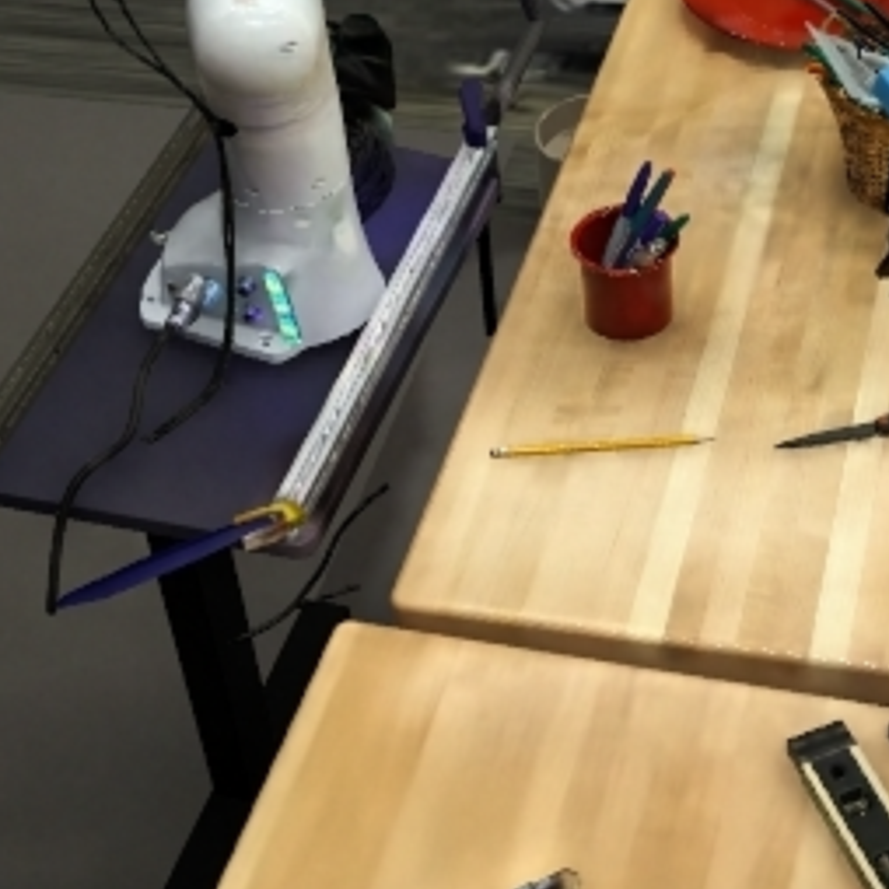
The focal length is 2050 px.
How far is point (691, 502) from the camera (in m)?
1.560
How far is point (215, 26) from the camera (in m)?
1.579
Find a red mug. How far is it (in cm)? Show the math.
Pixel: (607, 313)
Endpoints: (578, 273), (675, 273)
Apparent size = 675 − 578 = 97 px
Actual size ≈ 8.0 cm
Distance from the camera = focal length × actual size ÷ apparent size = 2050 × 8.0 ÷ 97 = 169.1 cm
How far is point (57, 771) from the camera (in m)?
2.547
